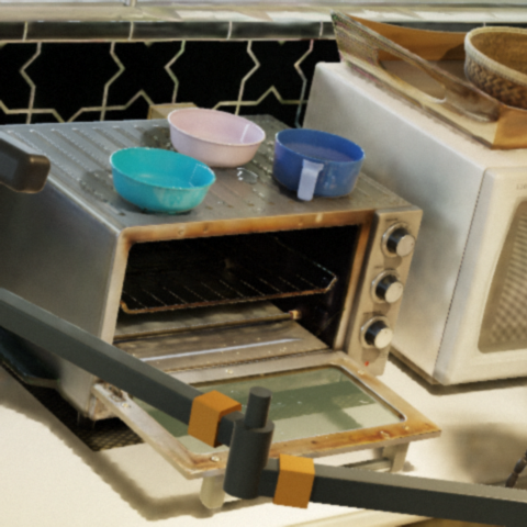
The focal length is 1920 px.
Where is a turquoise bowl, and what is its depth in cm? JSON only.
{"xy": [158, 181], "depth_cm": 212.9}
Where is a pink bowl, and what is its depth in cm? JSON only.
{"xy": [225, 141], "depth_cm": 229.8}
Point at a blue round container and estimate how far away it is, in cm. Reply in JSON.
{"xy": [312, 175], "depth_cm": 217.1}
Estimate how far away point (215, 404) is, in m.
1.325
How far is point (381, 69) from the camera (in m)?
2.481
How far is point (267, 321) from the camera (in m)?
2.298
